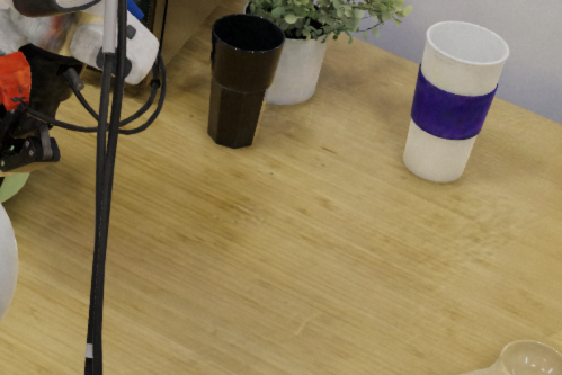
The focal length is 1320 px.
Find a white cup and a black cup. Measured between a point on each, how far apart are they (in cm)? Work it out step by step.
White cup: at (456, 101), depth ≈ 137.7 cm
Black cup: at (234, 44), depth ≈ 142.4 cm
Difference in the image plane ≈ 24.2 cm
Depth difference = 142.4 - 137.7 = 4.7 cm
Total distance = sqrt(difference in the image plane^2 + depth difference^2) = sqrt(24.2^2 + 4.7^2) = 24.7 cm
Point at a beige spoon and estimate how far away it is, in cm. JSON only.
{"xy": [532, 373], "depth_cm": 122.8}
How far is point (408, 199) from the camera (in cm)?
141.8
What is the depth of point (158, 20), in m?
1.42
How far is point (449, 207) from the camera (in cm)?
141.9
